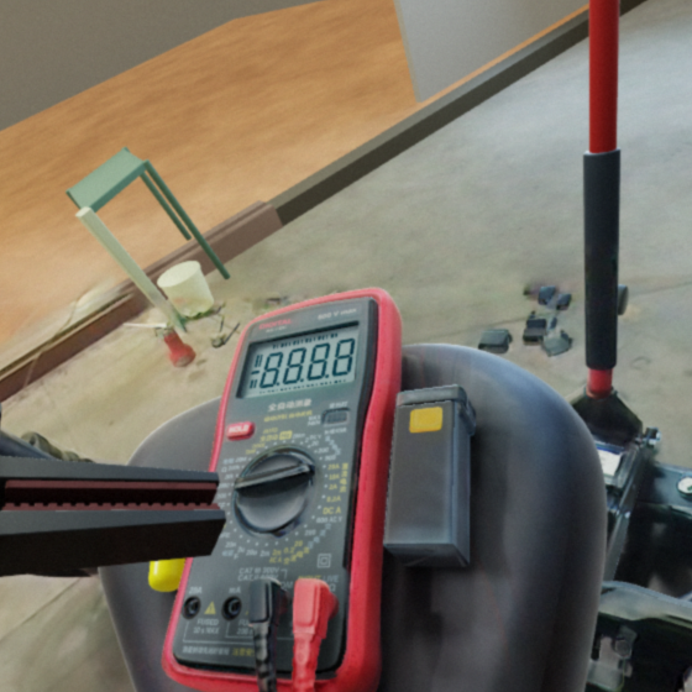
Measured from the camera, the small dark grey box at (439, 425) is 23.5 cm away.
The distance from the camera to point (496, 531) comes out to 22.5 cm.
From where the picture was taken, point (299, 556) is about 22.1 cm away.
The red lead plug at (324, 607) is at a depth of 19.4 cm.
In camera coordinates, the black lead plug at (263, 609) has a depth of 19.8 cm.
The estimated depth of point (501, 378) from the camera is 27.6 cm.
The distance from the camera to point (485, 649) comes out to 20.3 cm.
